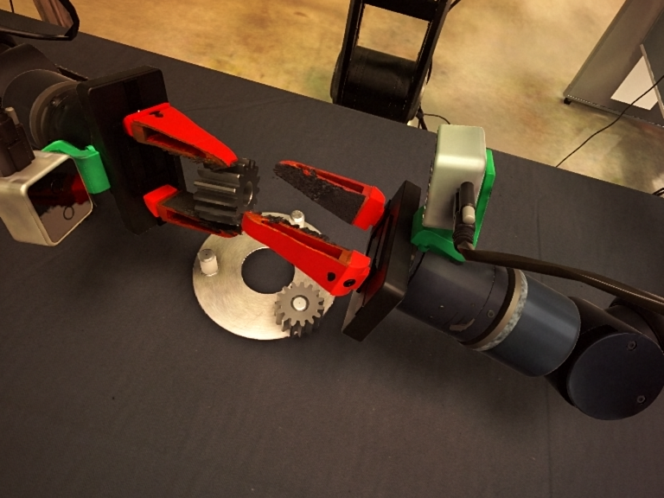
Looking at the steel gear located at (280, 309) and the spot at pixel (406, 229), what sits nearer the lens is the spot at pixel (406, 229).
The spot at pixel (529, 253) is at a depth of 0.45 meters.
Of the spot at pixel (367, 213) and the spot at pixel (264, 177), the lower depth value goes to the spot at pixel (367, 213).
The depth of the spot at pixel (92, 229) is 0.39 meters.
The 3D distance between the steel gear located at (280, 309) and the spot at pixel (406, 229) comes to 0.15 meters.
Out of the spot at pixel (537, 332) and the spot at pixel (186, 390), closest to the camera is the spot at pixel (537, 332).
The spot at pixel (92, 229) and the spot at pixel (529, 253) sit about 0.45 meters from each other.
